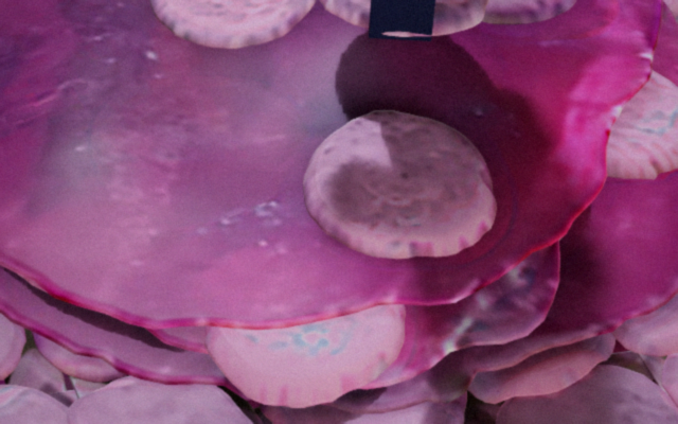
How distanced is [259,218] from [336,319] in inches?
2.56

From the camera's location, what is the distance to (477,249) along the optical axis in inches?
30.77

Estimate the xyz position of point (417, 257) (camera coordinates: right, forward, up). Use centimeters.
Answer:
(3.2, 77.7, -1.8)

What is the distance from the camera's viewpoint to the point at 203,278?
768mm

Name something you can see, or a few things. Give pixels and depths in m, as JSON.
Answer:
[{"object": "pink disc", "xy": [390, 172], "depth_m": 0.805}]

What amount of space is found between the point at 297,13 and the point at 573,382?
22.9cm

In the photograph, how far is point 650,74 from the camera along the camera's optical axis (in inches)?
34.45

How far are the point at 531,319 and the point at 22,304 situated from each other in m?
0.205

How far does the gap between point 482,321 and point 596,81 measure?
0.520 feet

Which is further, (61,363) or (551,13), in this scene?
(551,13)

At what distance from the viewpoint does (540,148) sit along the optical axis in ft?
2.716

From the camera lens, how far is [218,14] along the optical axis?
881 mm

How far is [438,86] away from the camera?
852 mm

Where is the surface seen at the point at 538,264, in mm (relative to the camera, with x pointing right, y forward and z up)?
(81, 783, -21)

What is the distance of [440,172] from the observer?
0.805 meters

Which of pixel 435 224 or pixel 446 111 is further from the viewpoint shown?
pixel 446 111

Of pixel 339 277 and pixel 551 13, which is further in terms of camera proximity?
pixel 551 13

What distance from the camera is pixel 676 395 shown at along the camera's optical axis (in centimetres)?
75.2
